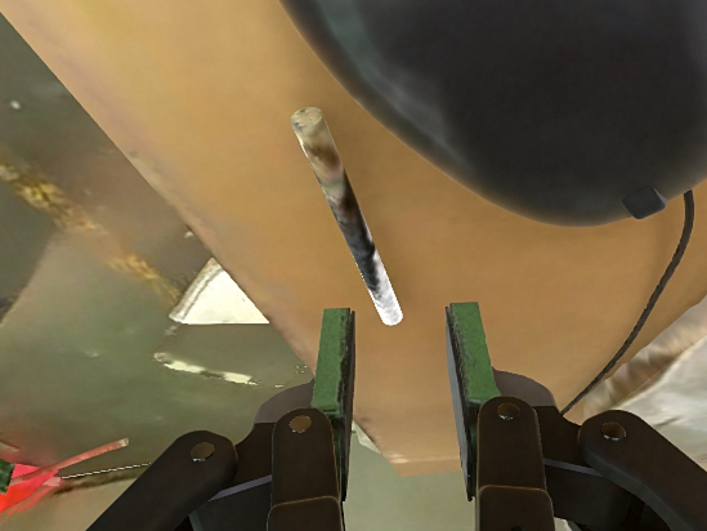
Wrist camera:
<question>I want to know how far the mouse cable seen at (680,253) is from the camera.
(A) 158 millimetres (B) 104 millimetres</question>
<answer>A</answer>
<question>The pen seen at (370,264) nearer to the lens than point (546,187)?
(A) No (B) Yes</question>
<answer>A</answer>
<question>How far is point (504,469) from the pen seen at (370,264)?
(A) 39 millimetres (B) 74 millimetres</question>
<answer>B</answer>
